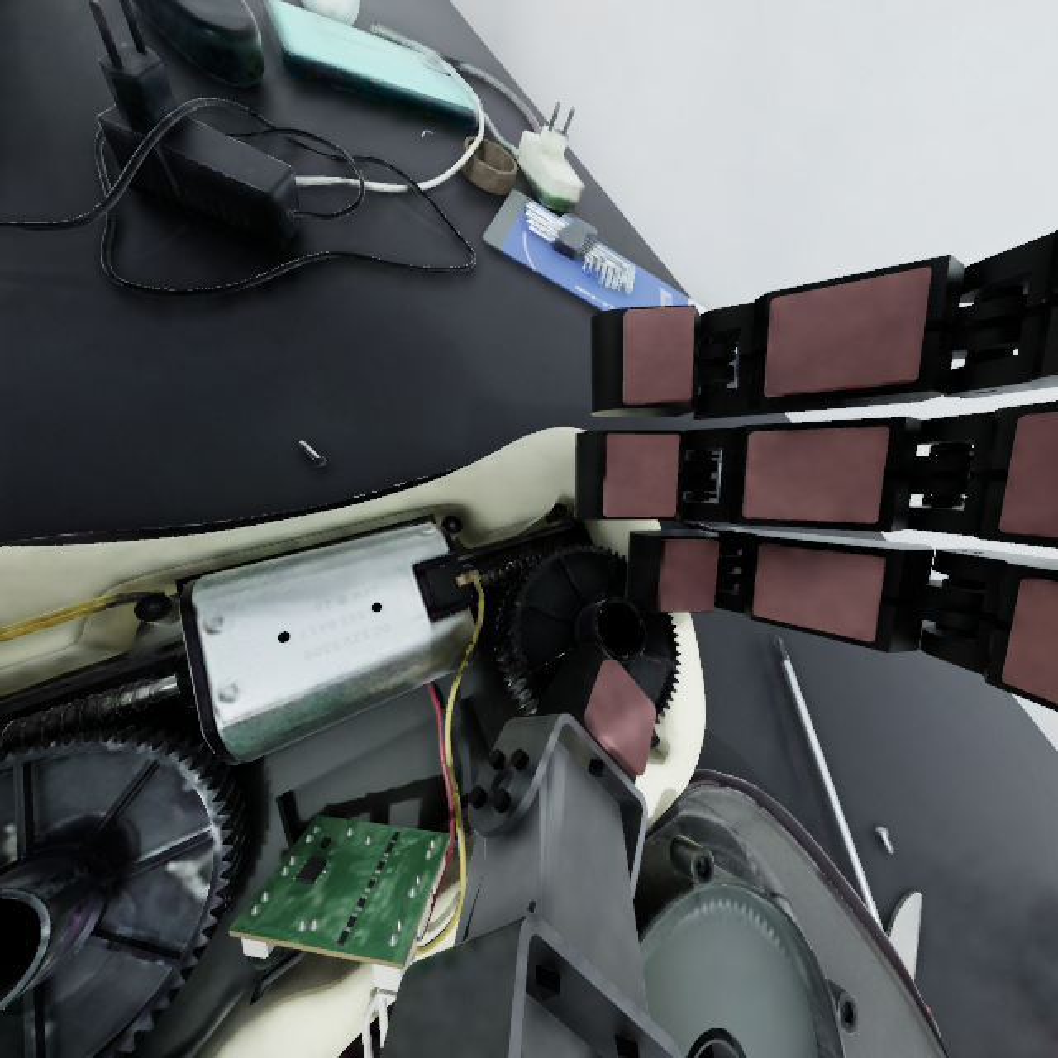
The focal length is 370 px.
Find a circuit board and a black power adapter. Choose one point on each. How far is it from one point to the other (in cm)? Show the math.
Circuit board: pixel (323, 876), depth ~ 9.3 cm
Black power adapter: pixel (230, 167), depth ~ 19.3 cm
Difference across the image ~ 29.3 cm
Depth difference = 19.3 - 9.3 = 10.0 cm
Distance = sqrt(difference across the image**2 + depth difference**2) = sqrt(29.3**2 + 10.0**2) = 31.0 cm
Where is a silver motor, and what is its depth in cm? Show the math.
Location: (247, 637)
Edge pixels: (236, 567), (310, 733)
Size in pixels = sqrt((310 - 236)**2 + (733 - 567)**2) = 182 px
Physical size ~ 4.8 cm
Depth = focal length * physical size / size in pixels = 370 * 4.8 / 182 = 9.8 cm
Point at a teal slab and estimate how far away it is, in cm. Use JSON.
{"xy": [328, 61], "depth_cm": 30.0}
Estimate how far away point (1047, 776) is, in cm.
29.5
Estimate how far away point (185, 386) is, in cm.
17.1
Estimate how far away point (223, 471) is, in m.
0.162
